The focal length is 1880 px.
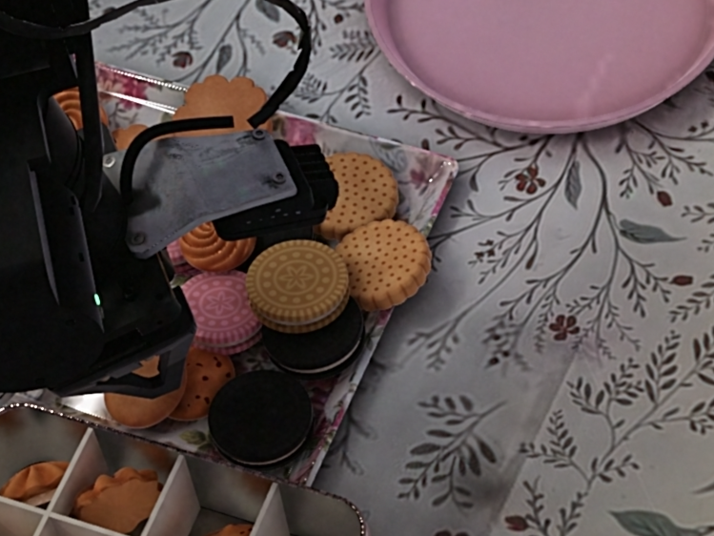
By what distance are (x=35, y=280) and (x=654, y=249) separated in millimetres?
391

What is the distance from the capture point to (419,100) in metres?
0.996

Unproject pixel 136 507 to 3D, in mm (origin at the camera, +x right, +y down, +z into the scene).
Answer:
(-99, 108, 847)

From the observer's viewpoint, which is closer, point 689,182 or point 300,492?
point 300,492

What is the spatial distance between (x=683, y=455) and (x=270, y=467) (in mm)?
191

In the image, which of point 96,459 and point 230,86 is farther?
point 230,86

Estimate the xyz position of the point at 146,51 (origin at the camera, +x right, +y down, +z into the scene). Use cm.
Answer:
(-11.6, -11.8, 103.0)

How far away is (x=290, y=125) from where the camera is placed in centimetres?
98.0

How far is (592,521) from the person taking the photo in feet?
2.779

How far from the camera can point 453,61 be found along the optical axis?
1.005m

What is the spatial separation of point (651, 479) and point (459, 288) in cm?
13.9

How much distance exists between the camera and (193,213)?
2.516 ft

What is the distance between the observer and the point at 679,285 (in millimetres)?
916

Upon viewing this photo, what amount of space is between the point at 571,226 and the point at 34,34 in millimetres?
393

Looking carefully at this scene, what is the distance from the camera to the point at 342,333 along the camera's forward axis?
35.02 inches

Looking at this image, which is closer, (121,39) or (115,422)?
(115,422)

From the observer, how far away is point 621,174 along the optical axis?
3.141 ft
